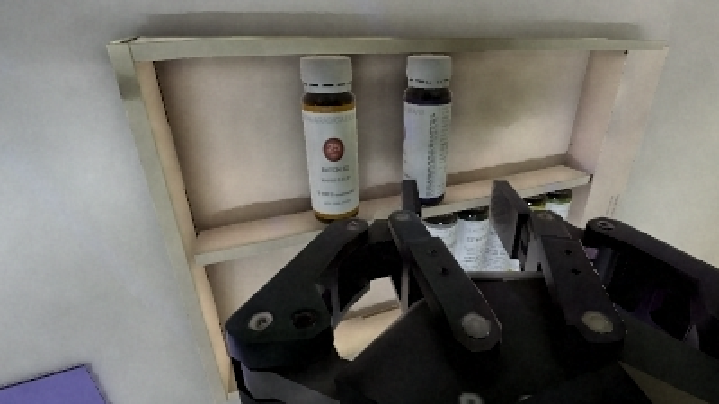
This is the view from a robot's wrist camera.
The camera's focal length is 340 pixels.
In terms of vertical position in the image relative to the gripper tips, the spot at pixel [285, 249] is further down.
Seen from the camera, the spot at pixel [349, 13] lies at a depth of 16.0 cm.
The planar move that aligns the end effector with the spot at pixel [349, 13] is 4.9 cm to the left and 8.4 cm up.
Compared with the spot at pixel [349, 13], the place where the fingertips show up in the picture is lower.
